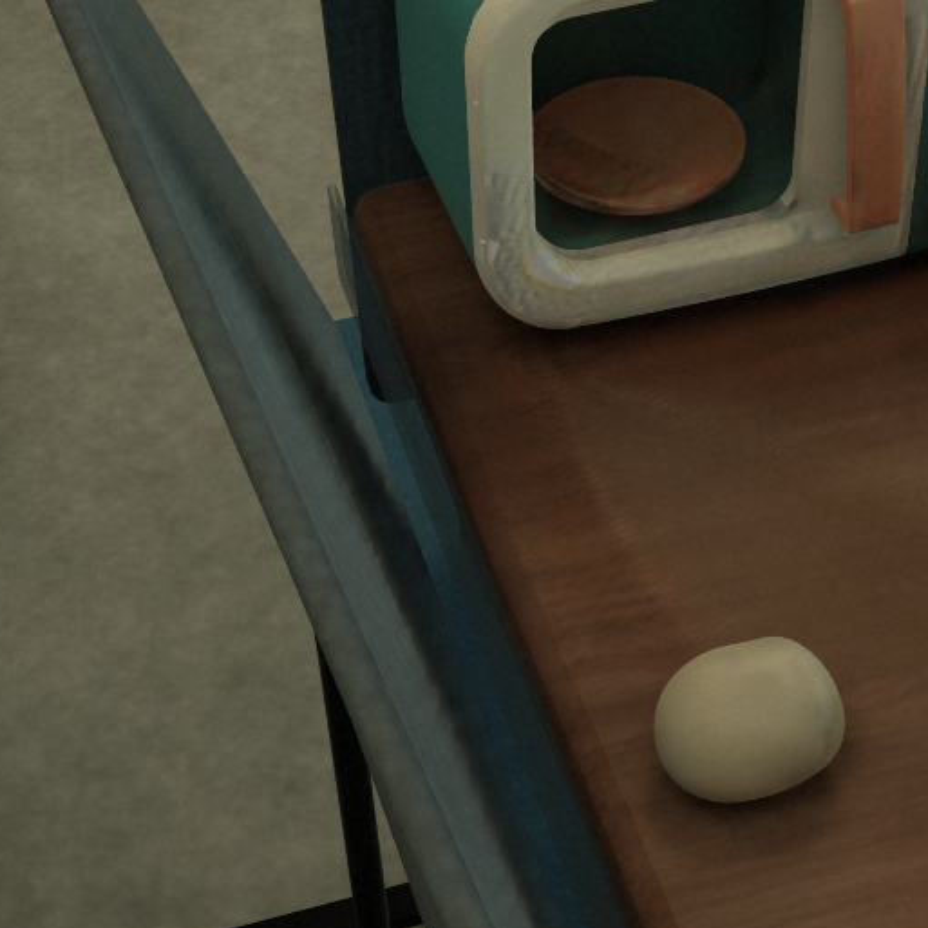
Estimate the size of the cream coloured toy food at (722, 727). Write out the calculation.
Real span ≈ 5.3 cm
Opposite edges: (655, 744), (839, 698)
Span in the image = √((839 − 655)² + (744 − 698)²) = 190 px
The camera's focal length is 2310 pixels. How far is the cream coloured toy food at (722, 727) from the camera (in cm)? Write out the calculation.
Distance = focal length × real span / span in the image = 2310 × 5.3 / 190 = 64.4 cm
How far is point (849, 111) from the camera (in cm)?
74.9
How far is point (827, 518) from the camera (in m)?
0.740
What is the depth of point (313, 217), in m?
1.937
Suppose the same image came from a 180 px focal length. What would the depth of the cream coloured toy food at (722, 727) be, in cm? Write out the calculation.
Distance = focal length × real span / span in the image = 180 × 5.3 / 190 = 5.0 cm
